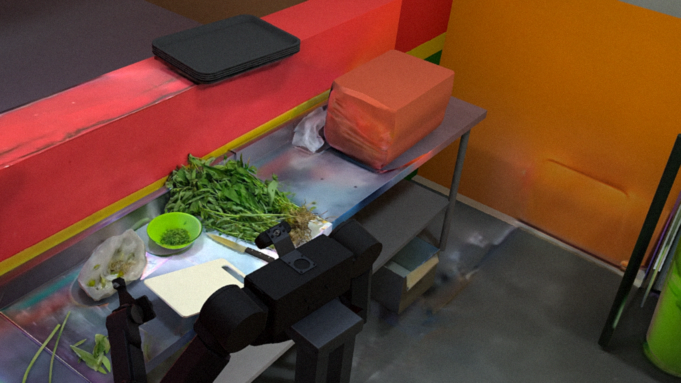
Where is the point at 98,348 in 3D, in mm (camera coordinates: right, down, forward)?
(-678, 439, 2089)

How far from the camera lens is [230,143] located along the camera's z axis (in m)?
2.856

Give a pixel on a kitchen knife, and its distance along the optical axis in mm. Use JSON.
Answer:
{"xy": [249, 251], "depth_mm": 2481}

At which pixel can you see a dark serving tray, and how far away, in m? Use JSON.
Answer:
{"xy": [201, 50], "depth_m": 2.701}

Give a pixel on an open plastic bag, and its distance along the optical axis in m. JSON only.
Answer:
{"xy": [96, 268], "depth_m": 2.306}

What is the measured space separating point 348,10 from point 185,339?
5.536ft

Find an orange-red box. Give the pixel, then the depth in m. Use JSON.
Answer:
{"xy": [376, 115], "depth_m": 2.837}

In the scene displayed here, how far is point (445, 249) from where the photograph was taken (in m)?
3.974

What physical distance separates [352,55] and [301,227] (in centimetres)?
106.5

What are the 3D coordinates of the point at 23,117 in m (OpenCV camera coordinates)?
(-0.971, -0.227, 2.284)

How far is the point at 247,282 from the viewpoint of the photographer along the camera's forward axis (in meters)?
1.745

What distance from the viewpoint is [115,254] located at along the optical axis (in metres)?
2.387

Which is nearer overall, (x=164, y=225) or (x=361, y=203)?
(x=164, y=225)

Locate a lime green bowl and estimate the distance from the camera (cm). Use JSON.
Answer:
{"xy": [164, 224], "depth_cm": 253.7}

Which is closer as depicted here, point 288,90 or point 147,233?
point 147,233

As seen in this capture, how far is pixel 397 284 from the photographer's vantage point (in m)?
3.452

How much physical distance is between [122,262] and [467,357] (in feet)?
5.483

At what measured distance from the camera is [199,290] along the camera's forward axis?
223.3 centimetres

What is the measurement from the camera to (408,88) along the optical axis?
2940 millimetres

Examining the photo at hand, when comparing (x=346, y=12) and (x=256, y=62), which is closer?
(x=256, y=62)

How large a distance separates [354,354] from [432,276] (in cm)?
62.2

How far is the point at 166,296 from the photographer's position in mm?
2168
